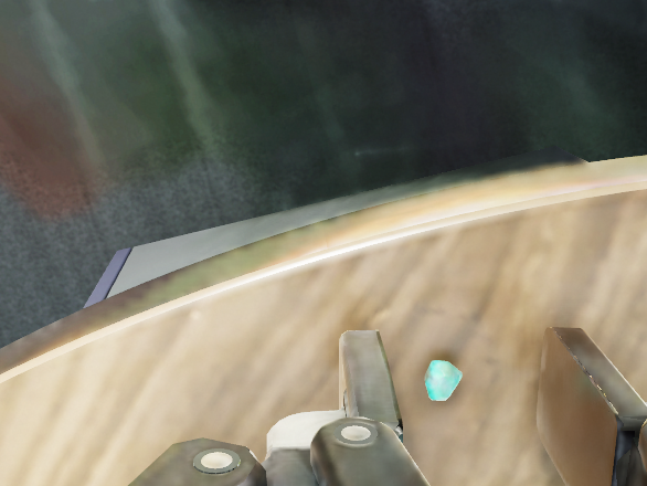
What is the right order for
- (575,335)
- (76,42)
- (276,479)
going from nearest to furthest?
(276,479), (575,335), (76,42)

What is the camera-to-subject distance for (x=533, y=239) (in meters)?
0.176

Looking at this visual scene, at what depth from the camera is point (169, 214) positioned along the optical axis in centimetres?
123.1

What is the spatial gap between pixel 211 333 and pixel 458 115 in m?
1.080

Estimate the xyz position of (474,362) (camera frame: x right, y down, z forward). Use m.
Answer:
(0.029, 0.023, 0.182)

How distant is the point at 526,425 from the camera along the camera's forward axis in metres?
0.185

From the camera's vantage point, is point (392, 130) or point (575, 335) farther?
point (392, 130)

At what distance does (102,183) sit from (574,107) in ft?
2.043

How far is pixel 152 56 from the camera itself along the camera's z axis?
3.872ft

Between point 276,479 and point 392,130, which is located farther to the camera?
point 392,130

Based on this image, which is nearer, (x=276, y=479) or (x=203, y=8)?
(x=276, y=479)

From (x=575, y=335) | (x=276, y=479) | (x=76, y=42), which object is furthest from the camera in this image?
(x=76, y=42)

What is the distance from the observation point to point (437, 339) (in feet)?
0.591

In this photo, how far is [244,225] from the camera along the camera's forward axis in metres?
1.130

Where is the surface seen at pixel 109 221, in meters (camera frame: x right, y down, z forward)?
(-0.281, -0.028, 1.228)

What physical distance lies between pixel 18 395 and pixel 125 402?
20 mm

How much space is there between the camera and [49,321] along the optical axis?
4.119 feet

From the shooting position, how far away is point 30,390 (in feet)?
0.586

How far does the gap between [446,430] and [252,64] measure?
1.046m

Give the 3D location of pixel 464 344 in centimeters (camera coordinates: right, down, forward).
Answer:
(2.7, 1.9, 18.1)

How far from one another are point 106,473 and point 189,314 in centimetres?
3.7

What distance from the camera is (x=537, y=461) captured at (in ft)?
0.615

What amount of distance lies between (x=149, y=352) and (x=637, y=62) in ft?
3.809
